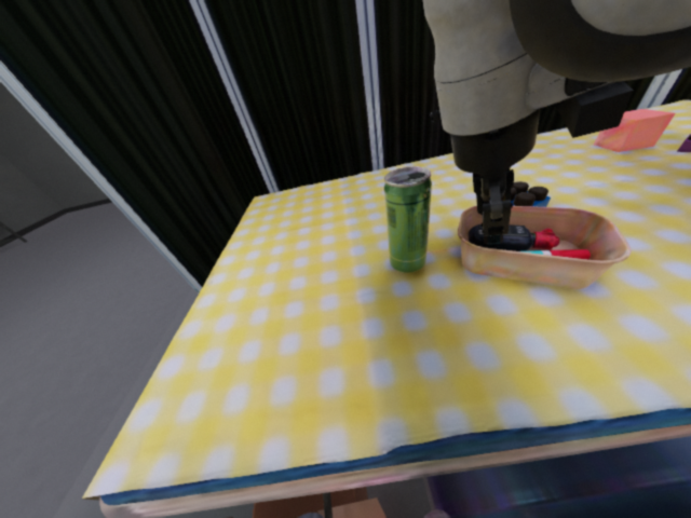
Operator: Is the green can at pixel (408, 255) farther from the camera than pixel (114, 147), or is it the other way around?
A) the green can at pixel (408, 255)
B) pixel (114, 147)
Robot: B
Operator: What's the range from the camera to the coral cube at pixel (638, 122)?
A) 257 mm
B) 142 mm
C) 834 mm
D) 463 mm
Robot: D
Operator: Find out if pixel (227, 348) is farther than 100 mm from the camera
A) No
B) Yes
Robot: B
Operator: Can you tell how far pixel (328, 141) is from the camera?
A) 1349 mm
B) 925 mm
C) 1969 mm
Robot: B
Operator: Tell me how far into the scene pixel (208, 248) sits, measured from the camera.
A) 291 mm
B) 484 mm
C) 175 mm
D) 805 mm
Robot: D
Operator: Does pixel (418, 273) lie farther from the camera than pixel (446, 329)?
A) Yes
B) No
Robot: A
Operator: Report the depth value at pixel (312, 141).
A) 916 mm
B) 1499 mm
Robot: A
